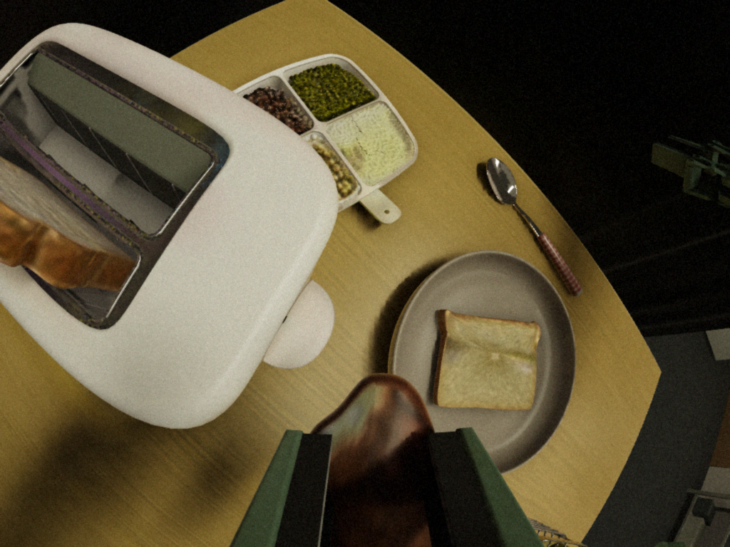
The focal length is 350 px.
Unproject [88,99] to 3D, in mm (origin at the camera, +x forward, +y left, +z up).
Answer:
(111, 129, 82)

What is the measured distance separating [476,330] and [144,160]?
0.916 ft

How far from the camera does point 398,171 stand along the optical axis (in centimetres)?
31.2

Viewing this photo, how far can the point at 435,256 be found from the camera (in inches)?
12.75

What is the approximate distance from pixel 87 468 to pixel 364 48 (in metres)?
0.53

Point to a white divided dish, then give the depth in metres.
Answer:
(276, 82), 0.297 metres

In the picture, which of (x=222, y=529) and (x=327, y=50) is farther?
(x=327, y=50)

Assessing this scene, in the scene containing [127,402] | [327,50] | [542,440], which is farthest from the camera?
[327,50]

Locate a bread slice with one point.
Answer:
[490,366]

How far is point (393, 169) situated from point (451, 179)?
7.3 centimetres

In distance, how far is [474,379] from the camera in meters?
0.29

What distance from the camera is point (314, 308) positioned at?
0.502 ft

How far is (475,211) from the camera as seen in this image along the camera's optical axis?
349 millimetres

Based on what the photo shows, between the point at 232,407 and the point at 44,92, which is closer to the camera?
the point at 44,92

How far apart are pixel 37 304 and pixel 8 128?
9.5cm

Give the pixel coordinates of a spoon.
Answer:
(495, 172)

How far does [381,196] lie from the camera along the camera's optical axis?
30.0 cm

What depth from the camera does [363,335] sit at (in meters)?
0.29

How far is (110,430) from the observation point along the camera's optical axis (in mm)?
211

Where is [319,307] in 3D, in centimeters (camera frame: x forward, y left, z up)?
(15.4, 2.0, -1.5)
